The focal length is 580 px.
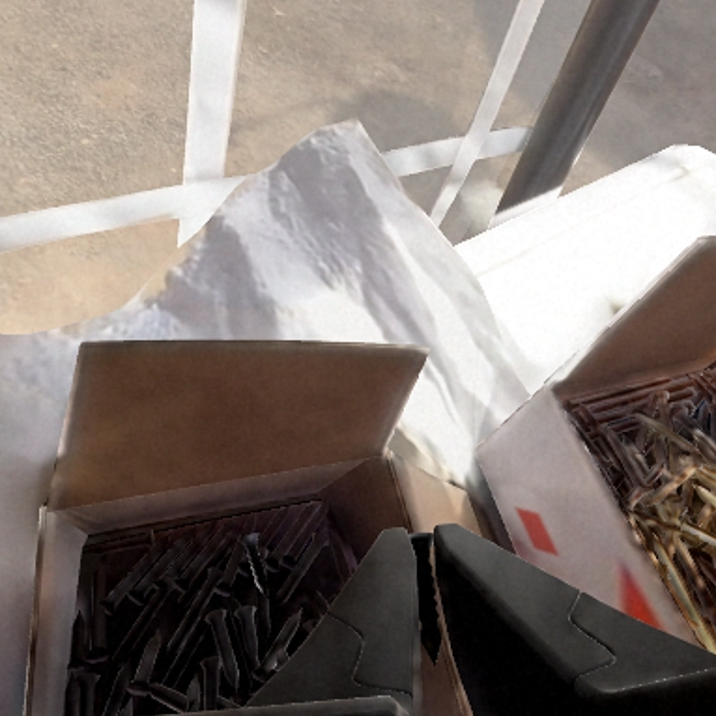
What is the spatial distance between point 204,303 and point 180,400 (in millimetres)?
111

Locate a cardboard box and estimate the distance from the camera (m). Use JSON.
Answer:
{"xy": [240, 425], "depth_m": 0.122}

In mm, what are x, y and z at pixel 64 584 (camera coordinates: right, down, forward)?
(-69, 53, 136)

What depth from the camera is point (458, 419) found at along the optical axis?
8.61 inches

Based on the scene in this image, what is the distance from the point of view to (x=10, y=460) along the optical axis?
0.571 feet

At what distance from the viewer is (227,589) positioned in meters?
0.147

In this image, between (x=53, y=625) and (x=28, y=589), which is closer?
(x=53, y=625)

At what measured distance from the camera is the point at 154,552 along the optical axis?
0.504ft

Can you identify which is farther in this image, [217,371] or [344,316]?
[344,316]

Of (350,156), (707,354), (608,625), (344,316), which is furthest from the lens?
(350,156)

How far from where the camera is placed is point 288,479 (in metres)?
0.156

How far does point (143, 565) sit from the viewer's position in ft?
0.493

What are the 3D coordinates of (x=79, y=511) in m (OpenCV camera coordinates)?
(-0.065, 0.036, 0.135)

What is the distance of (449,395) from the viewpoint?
0.223 m

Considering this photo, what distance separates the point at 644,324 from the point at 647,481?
43 millimetres

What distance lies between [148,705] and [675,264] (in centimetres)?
15.4

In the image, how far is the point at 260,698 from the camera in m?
0.053

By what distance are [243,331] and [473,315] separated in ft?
0.294
